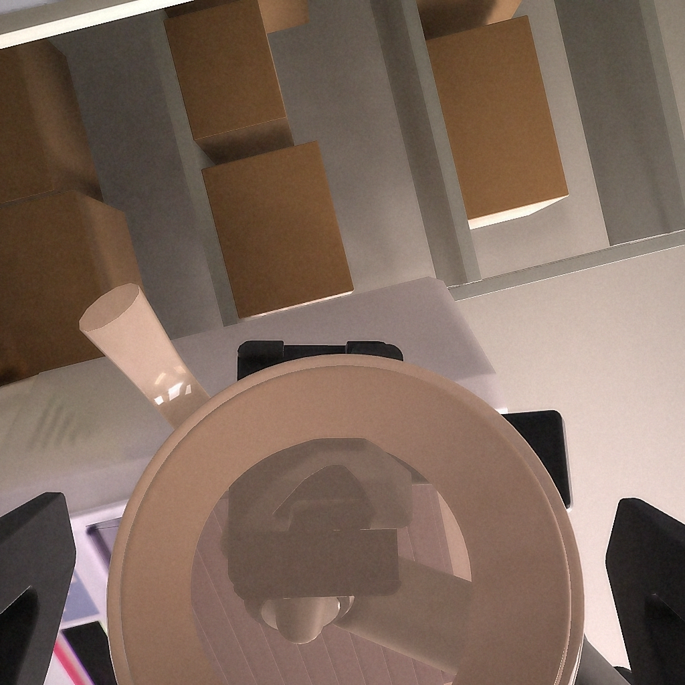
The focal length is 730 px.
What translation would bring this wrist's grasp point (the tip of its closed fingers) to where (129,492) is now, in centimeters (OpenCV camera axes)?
(-35.6, 22.0, 109.5)

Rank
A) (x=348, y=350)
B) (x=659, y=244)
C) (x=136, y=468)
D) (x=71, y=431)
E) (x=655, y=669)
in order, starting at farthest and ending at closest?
(x=659, y=244) > (x=71, y=431) > (x=136, y=468) > (x=348, y=350) > (x=655, y=669)

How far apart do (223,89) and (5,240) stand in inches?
25.35

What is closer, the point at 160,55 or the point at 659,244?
the point at 160,55

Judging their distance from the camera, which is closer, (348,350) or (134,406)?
(348,350)

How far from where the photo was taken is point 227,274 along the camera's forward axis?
5.858 ft

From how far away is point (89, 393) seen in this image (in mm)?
1464

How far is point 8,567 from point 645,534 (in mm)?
88

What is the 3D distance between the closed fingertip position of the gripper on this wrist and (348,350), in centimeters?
18.8

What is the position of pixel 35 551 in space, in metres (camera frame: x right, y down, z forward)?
(-0.044, 0.030, 0.103)

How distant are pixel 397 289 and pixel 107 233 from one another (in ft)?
2.79

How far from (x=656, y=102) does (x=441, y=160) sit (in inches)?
21.42

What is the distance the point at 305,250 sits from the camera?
1790 mm

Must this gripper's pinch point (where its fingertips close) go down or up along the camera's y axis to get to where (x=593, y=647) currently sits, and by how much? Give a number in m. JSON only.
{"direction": "down", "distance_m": 0.182}

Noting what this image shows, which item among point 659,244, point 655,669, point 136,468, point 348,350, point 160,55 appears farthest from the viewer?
point 659,244

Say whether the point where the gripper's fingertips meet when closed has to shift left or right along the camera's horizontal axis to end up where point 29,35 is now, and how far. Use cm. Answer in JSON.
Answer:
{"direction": "left", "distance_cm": 34.8}

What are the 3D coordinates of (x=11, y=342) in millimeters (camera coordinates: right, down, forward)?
(-810, 1, 1774)

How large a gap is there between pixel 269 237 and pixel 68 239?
48.7cm

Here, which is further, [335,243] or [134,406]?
[335,243]

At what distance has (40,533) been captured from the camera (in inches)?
4.12

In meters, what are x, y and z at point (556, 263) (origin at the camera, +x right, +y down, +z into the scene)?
(0.545, -0.202, 1.849)

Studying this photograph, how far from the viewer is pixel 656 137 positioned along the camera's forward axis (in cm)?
180.3

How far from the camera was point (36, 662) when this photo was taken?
0.10 m

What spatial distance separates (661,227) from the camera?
1.89 metres

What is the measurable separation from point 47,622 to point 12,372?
1.84 meters

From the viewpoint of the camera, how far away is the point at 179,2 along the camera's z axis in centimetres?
81.5

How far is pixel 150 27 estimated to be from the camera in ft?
5.65
